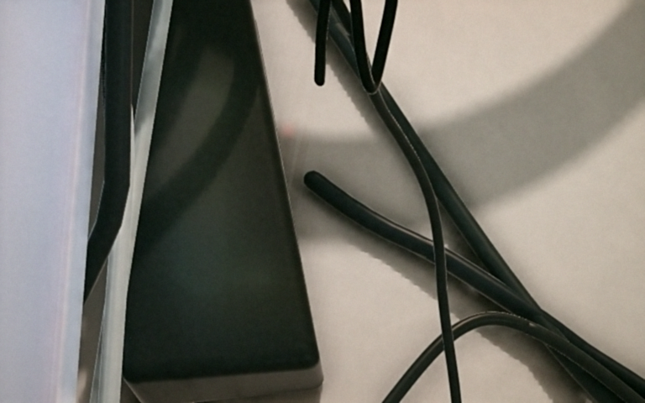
The range offset of the surface at (363, 210) beyond the surface at (83, 97) is 0.252 m.
Looking through the camera, the surface at (196, 54) is about 0.535 m away.
As the crow flies, the surface at (243, 374) to the surface at (363, 210) is 0.076 m.
The camera sees the surface at (427, 359) at a depth of 0.501 m.
Going straight from the surface at (126, 215) to the surface at (395, 75) covers 0.144 m.
The depth of the surface at (395, 75) exceeds that of the surface at (243, 374) by 0.077 m.
